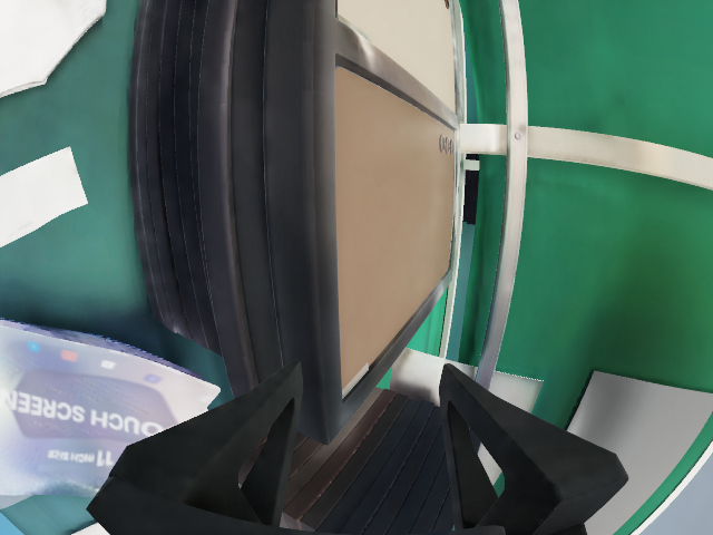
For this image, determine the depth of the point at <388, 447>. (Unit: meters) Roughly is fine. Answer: I'd say 0.40 m.
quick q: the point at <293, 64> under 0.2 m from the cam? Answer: yes
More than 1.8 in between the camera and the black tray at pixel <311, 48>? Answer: yes
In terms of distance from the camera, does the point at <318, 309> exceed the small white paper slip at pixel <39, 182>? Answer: no
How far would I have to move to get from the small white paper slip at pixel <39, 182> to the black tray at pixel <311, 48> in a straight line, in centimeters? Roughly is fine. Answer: ~25 cm
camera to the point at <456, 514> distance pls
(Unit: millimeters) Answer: 75 mm, roughly.
